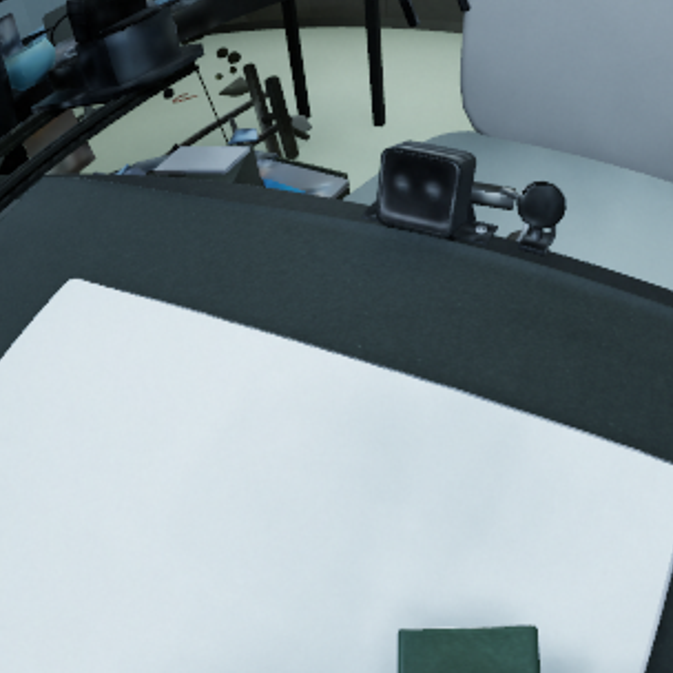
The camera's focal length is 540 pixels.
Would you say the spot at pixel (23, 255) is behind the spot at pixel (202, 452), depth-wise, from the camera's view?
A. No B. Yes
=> B
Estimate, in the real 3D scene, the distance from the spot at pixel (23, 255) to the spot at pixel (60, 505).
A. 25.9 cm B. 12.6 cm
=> A
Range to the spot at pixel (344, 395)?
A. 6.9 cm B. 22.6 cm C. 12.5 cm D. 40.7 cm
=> B
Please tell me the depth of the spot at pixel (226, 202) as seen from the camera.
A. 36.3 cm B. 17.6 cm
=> A
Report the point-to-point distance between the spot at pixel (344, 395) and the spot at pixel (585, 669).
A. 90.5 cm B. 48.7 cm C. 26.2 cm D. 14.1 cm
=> D
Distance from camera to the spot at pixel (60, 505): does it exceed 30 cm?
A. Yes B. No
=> B
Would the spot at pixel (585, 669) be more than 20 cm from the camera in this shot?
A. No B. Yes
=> A
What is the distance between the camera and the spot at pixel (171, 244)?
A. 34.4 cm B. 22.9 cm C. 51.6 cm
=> A
